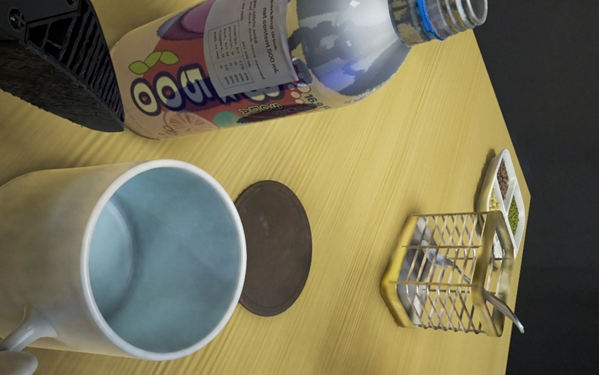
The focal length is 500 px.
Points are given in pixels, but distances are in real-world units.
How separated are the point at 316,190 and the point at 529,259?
44.41 inches

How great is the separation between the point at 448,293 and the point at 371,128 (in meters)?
0.178

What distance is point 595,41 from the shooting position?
2.745ft

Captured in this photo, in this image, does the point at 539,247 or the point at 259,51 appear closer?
the point at 259,51

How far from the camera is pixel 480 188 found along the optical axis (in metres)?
0.783

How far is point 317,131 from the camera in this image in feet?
1.431

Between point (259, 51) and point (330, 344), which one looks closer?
point (259, 51)

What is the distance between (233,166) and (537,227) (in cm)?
109.4

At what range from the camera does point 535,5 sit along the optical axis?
2.718 feet

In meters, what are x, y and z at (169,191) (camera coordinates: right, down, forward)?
(-0.060, 0.002, 0.232)

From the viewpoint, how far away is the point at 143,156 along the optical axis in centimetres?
29.2

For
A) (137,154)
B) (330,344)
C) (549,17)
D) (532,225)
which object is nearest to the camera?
(137,154)

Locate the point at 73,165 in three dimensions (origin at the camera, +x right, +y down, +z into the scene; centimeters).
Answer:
(-11.6, -1.2, 25.8)

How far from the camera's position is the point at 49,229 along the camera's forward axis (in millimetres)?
177

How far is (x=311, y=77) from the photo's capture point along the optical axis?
0.200m

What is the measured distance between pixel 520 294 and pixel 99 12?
1368 mm

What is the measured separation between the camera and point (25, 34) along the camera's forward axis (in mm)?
118
